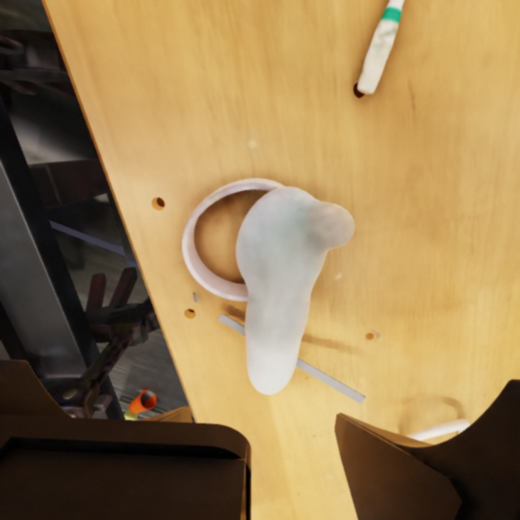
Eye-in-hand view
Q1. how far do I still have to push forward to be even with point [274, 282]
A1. 0.030 m

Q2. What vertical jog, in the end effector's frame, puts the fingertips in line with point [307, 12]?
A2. 0.188 m up

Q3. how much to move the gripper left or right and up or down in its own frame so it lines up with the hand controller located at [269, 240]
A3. 0.002 m to the right, 0.084 m up

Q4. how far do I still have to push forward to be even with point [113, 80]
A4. 0.069 m

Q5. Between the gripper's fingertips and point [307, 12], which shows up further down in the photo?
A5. the gripper's fingertips

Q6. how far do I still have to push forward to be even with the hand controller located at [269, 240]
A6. 0.031 m

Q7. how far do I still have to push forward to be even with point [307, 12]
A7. 0.070 m

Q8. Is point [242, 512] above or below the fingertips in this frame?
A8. below

